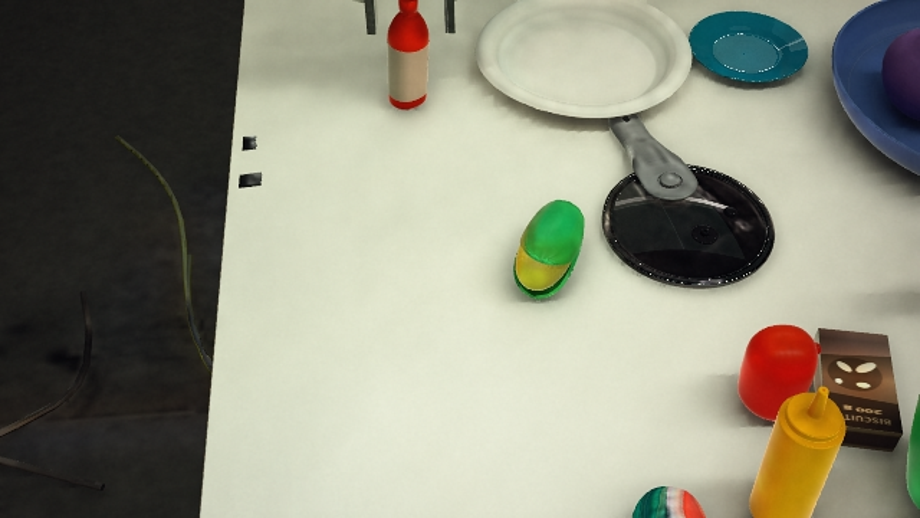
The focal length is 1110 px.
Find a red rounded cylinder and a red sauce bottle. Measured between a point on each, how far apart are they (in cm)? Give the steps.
Red rounded cylinder: at (785, 371), depth: about 63.5 cm
Red sauce bottle: at (408, 26), depth: about 83.3 cm
Offset across the image: about 32.9 cm
Depth offset = 83.3 - 63.5 = 19.8 cm
Straight-line distance = sqrt(offset across the image^2 + depth offset^2) = sqrt(32.9^2 + 19.8^2) = 38.4 cm
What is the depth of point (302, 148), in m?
0.855
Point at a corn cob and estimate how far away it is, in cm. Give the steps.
Pixel: (548, 242)
Edges: (532, 297), (565, 200)
Span in the image = sqrt((565 - 532)^2 + (297 - 200)^2) = 102 px
True span: about 7.3 cm
Distance from the camera = focal length * true span / span in the image = 1110 * 7.3 / 102 = 79.4 cm
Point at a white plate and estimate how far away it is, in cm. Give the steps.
Pixel: (650, 65)
Edges: (476, 58), (691, 58)
Span in the image = 691 - 476 = 215 px
True span: about 17.5 cm
Distance from the camera = focal length * true span / span in the image = 1110 * 17.5 / 215 = 90.3 cm
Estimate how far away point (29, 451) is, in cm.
158.0
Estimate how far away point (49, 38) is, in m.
2.280
